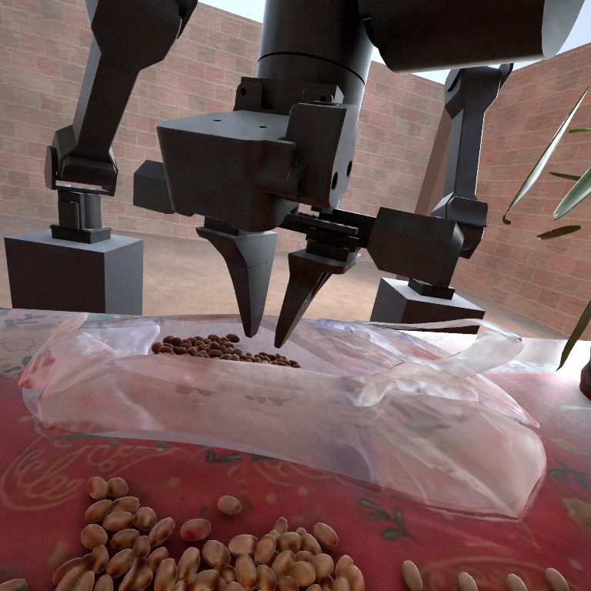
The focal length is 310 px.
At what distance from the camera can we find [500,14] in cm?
9.2

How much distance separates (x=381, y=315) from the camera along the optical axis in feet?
1.995

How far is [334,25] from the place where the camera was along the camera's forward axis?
0.431 ft

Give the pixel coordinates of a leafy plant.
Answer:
(575,195)

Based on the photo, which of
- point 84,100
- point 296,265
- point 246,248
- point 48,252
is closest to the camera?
point 296,265

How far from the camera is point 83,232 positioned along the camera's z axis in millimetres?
485

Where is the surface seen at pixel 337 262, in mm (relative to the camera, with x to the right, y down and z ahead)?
(22, -17, 159)

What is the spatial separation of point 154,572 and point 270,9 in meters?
0.227

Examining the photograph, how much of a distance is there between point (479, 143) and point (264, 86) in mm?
521

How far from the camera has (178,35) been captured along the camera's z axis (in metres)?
0.318

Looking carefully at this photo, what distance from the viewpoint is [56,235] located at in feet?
1.594

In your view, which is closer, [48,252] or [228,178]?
[228,178]

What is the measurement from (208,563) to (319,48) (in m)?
0.206

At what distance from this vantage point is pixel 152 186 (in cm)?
17.7

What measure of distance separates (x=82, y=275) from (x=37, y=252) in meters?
0.068

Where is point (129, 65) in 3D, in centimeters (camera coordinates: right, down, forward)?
(-18.0, -24.9, 33.2)

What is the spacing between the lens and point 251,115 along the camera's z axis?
0.444ft

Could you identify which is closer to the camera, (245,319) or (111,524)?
(111,524)

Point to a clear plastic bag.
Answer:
(385,382)
